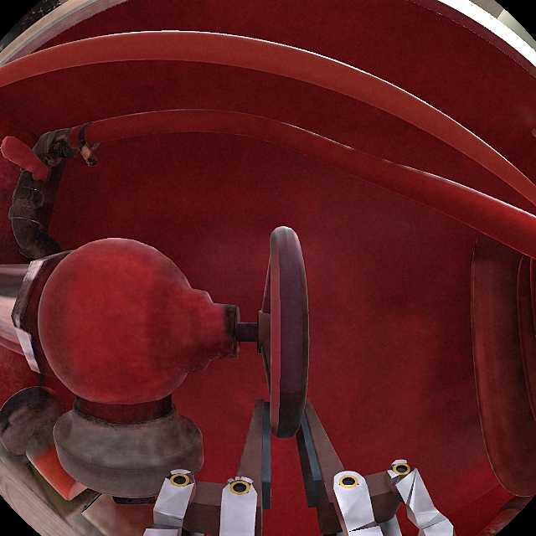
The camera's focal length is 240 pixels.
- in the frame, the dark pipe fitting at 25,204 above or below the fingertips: above
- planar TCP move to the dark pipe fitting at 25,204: 237mm to the left, 141mm up
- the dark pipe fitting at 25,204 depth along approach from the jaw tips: 22mm
